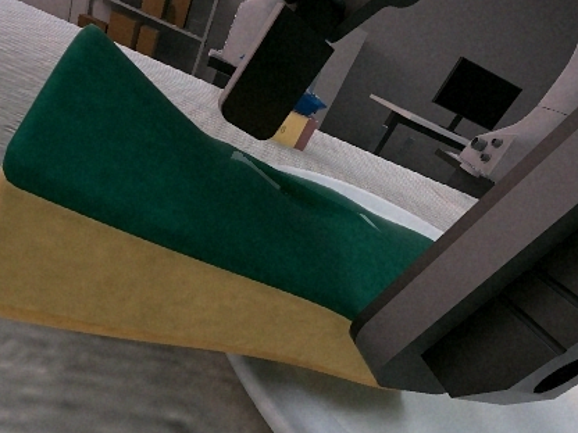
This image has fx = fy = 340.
The yellow green sponge @ (239,276) and pixel (285,115) are 9 cm apart.
Looking through the camera, the yellow green sponge @ (239,276) is about 4 cm away.
From the viewpoint of this photo, pixel (246,423) is 6 cm away.
From the lens, pixel (342,358) is about 6 cm away.
